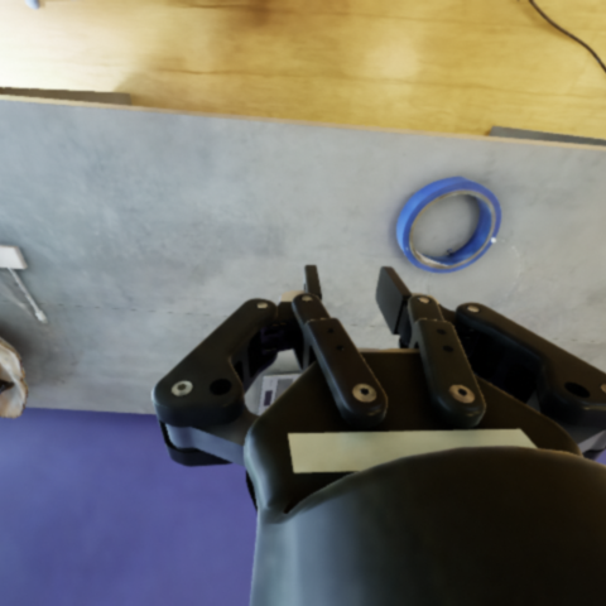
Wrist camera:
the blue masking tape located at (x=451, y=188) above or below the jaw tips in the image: above
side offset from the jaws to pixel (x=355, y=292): 1.7 in right
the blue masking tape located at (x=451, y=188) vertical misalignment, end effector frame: 1.1 in up
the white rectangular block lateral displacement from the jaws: 14.1 in left
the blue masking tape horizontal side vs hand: right
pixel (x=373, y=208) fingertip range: 6.6 in
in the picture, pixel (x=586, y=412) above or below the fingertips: below
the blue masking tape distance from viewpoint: 10.8 in
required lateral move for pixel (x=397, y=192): right
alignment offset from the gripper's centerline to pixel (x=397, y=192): 2.9 in right, then 0.8 in up
